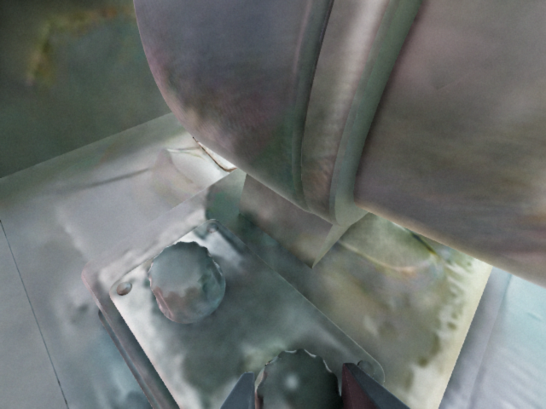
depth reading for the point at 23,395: 13.9 centimetres.
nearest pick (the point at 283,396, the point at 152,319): The point at 283,396.
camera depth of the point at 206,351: 9.0 centimetres.
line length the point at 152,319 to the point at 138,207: 16.3 centimetres.
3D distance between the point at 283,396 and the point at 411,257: 10.4 centimetres.
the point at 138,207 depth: 23.3 centimetres.
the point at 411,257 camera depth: 13.6 centimetres.
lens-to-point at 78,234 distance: 21.2 centimetres.
